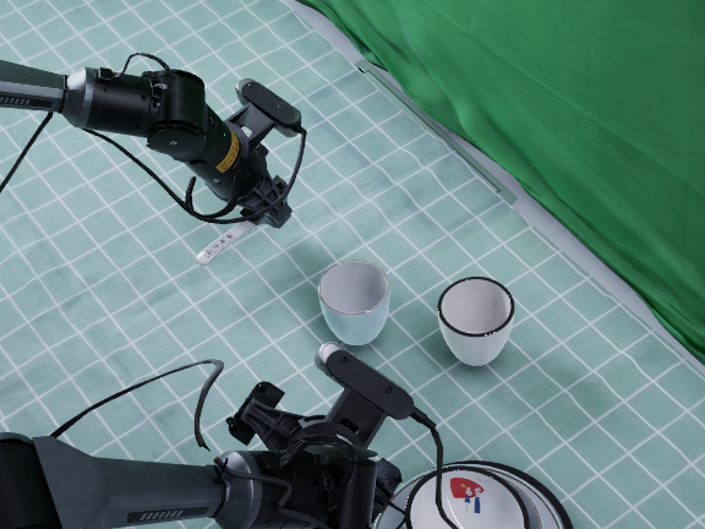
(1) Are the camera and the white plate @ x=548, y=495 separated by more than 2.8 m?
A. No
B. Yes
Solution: A
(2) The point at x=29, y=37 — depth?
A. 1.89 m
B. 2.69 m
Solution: A
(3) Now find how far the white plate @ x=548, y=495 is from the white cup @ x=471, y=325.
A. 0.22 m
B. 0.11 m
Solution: A
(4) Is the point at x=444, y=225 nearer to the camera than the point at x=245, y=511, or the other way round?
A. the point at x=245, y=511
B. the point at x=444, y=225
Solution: A
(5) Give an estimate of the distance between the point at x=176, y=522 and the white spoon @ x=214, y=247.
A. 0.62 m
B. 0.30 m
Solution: B
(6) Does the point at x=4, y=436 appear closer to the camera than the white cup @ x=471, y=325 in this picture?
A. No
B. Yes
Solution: B
